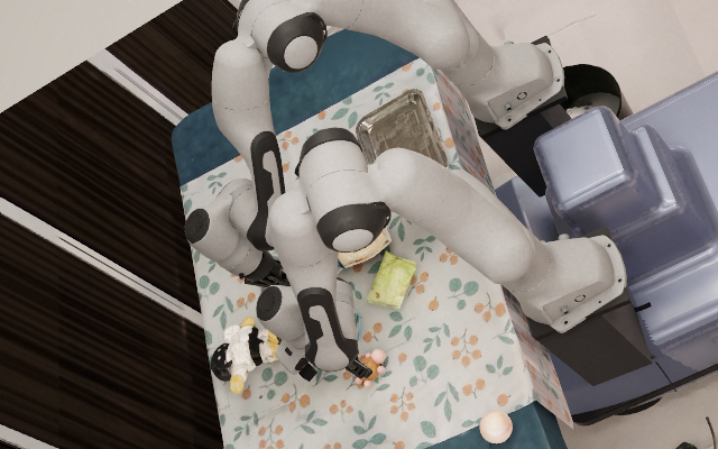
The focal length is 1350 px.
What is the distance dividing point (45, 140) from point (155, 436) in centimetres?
78.9

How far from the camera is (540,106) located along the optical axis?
9.426 feet

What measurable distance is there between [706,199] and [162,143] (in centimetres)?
147.9

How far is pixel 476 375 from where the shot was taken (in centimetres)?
270.6

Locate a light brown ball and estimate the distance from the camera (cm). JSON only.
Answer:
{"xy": [493, 424], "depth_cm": 257.4}

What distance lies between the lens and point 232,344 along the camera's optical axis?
2978mm

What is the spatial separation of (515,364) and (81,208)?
48.52 inches

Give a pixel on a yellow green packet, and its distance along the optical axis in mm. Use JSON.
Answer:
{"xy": [386, 290], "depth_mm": 2887}

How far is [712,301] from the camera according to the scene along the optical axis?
113.11 inches

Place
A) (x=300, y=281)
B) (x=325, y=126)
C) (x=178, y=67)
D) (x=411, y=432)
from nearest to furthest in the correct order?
(x=300, y=281) → (x=411, y=432) → (x=325, y=126) → (x=178, y=67)

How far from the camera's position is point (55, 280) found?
318.3 centimetres

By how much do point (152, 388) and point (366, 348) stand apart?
0.79m

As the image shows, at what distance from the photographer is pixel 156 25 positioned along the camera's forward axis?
3.70 metres

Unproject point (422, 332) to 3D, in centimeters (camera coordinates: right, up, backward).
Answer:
(13.2, -22.6, -281.3)

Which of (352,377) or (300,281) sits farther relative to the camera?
(352,377)

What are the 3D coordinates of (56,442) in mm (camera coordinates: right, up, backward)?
(-691, -499, -3081)

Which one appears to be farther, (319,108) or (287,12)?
(319,108)

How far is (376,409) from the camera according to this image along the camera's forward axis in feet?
9.17

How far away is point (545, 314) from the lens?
8.543 ft
